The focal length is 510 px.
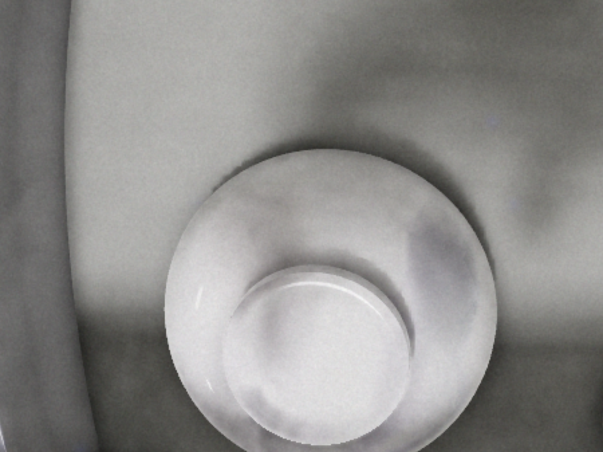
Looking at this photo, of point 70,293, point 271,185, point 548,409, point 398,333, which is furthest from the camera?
point 70,293

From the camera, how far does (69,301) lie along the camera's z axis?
252 millimetres

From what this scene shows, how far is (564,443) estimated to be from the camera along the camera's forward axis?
227 mm

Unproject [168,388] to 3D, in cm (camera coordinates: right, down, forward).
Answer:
(-7.2, 8.4, 25.4)

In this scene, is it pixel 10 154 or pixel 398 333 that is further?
pixel 10 154

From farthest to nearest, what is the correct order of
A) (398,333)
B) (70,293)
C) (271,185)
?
1. (70,293)
2. (271,185)
3. (398,333)

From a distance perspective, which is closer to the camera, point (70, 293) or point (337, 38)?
point (337, 38)

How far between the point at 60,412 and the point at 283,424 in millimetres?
136

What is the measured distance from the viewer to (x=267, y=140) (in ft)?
0.750

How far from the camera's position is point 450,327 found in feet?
0.624

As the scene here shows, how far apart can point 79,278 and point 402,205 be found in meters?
0.171

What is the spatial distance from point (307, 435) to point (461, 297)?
83 mm

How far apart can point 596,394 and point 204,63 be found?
0.255m

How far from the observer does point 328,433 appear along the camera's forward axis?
19.2 cm

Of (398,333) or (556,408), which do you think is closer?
(398,333)

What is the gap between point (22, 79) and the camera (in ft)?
0.708

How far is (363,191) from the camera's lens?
0.648 ft

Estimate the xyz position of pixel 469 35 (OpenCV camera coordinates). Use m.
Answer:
(0.073, -0.086, 0.208)

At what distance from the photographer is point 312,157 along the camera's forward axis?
0.215 metres

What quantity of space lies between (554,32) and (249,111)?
144mm

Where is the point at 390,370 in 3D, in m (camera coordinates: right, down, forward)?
(0.033, 0.055, 0.185)

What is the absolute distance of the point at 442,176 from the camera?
21.9 centimetres

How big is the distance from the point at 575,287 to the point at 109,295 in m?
0.233
